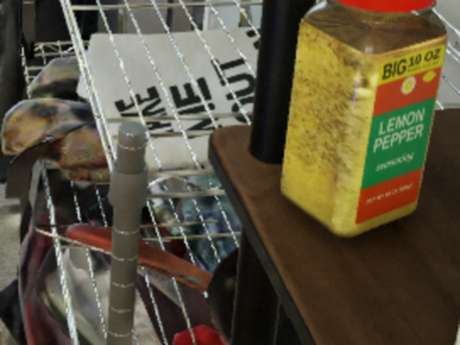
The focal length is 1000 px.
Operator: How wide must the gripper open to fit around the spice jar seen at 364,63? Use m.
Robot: 0.073
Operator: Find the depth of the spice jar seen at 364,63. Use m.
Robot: 0.476
